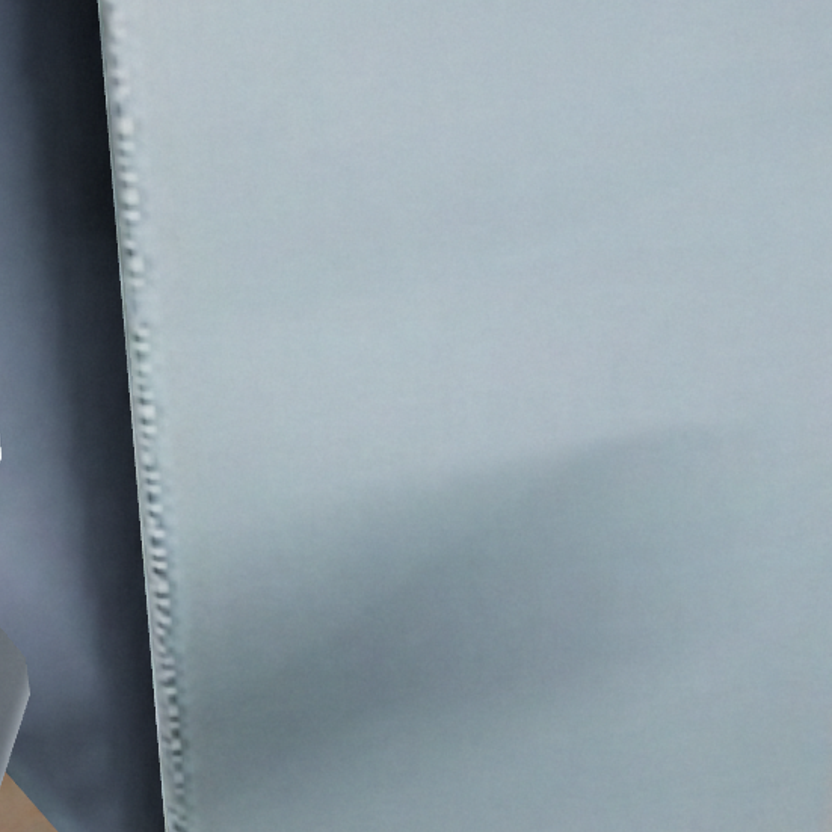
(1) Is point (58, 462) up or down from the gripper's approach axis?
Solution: down
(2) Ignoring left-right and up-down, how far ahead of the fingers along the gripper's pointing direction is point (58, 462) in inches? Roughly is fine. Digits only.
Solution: 2
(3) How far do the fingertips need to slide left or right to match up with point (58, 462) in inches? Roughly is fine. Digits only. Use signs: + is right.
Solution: -2
